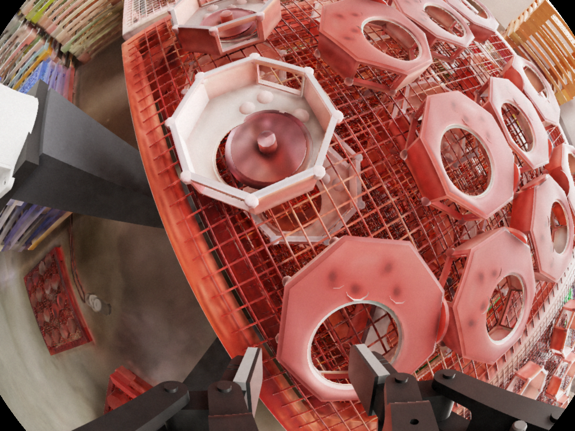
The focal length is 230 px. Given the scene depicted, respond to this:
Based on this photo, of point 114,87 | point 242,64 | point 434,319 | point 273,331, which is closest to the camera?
point 434,319

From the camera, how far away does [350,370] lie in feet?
0.33

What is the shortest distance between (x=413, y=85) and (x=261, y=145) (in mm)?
207

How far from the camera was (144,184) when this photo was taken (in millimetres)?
497

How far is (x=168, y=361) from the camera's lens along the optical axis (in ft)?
2.94

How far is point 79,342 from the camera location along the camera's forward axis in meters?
0.84

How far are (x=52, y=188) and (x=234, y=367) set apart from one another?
0.43m

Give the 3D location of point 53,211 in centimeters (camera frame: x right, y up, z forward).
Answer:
(-113.5, 1.8, 72.7)

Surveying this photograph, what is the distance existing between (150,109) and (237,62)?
0.366 ft

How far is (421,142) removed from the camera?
152 mm

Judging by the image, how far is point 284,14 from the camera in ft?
0.92

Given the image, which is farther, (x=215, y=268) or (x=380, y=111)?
(x=380, y=111)

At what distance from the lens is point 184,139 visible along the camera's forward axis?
173 millimetres

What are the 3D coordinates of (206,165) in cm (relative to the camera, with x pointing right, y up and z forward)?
(-6.4, 3.9, 17.5)

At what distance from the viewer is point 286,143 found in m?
0.18

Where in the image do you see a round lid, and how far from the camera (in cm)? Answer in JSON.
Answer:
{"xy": [284, 141], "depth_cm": 17.7}

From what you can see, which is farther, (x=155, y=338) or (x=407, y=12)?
(x=155, y=338)

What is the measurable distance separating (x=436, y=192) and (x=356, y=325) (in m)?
0.14
